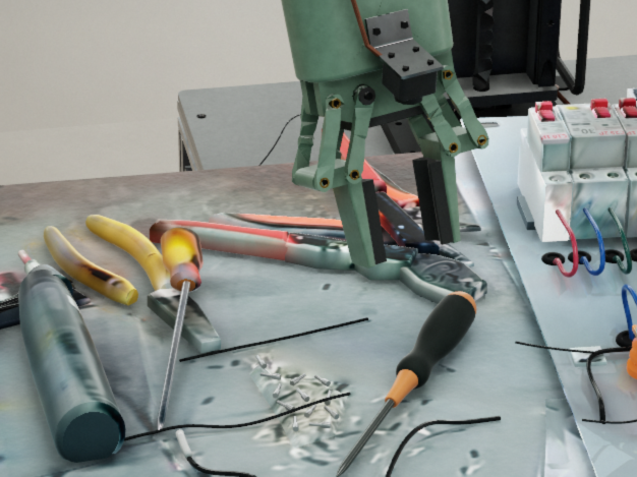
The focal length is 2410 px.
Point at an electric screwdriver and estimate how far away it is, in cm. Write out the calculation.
Pixel: (78, 377)
Edges: (29, 365), (94, 343)
Apparent span = √((94 − 29)² + (365 − 343)²) = 69 px
Real span ≈ 4.0 cm
Distance from the camera = focal length × real span / apparent span = 2410 × 4.0 / 69 = 139.7 cm
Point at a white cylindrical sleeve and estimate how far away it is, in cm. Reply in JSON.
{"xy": [180, 433], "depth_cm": 133.8}
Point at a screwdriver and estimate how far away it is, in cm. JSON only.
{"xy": [174, 239], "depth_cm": 147.2}
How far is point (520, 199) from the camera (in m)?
1.56
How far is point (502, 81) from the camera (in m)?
2.26
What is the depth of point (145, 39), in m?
3.33
